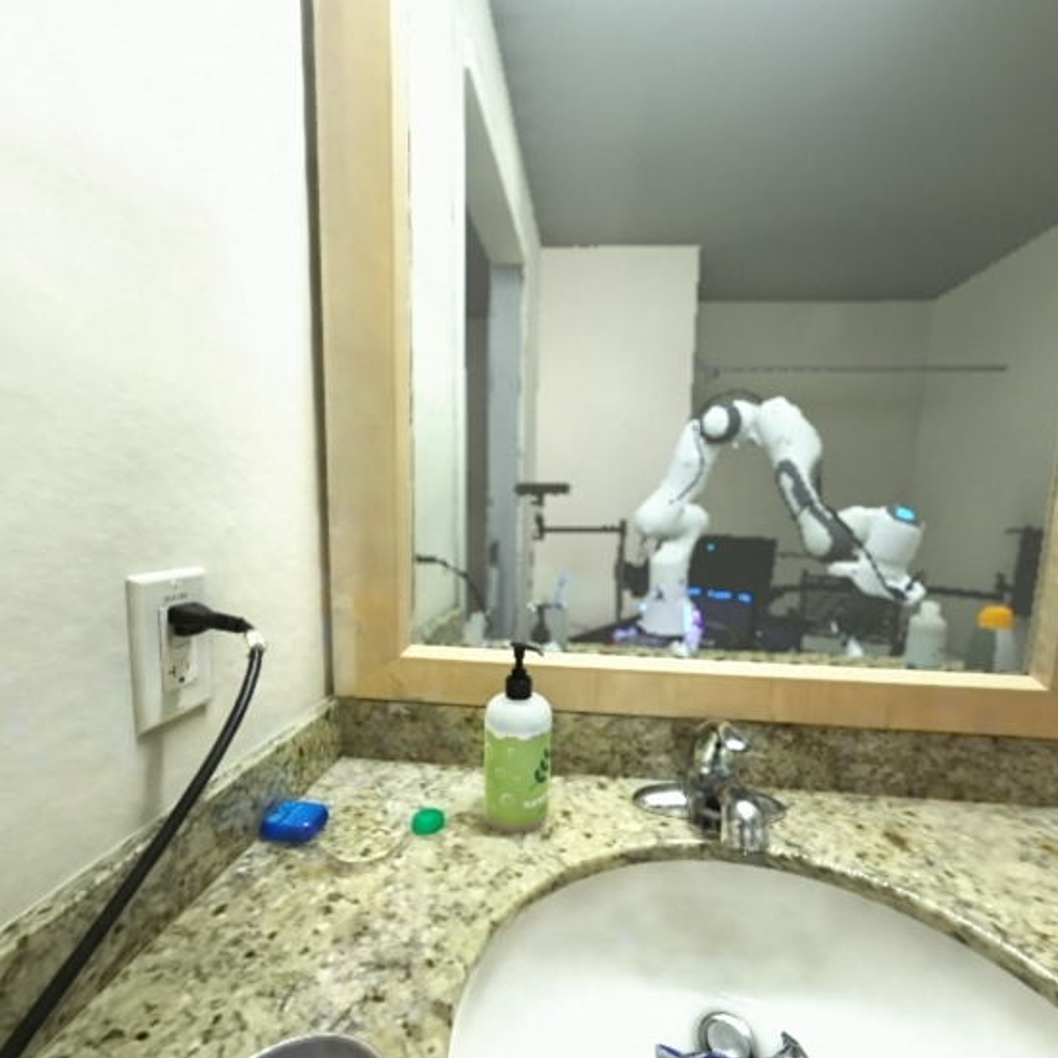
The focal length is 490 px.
Q: Give me the width of the green soap bottle seen at (528, 768), please.
A: ~64 millimeters
Q: From the image, estimate how long the green soap bottle seen at (528, 768) really is.
A: ~129 millimeters
Q: What is the direct line distance between the small blue block seen at (295, 814) and the faucet seen at (716, 755)?
A: ~413 millimeters
